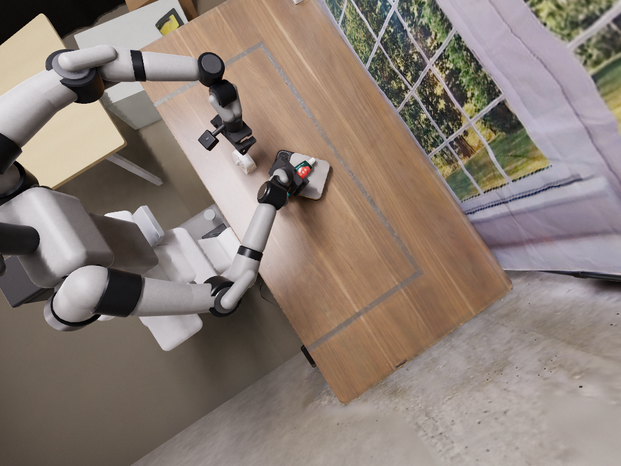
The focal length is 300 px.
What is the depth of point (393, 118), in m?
1.136
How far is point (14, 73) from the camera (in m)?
1.381
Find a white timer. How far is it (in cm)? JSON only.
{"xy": [248, 162], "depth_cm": 103.7}
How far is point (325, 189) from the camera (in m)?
1.106
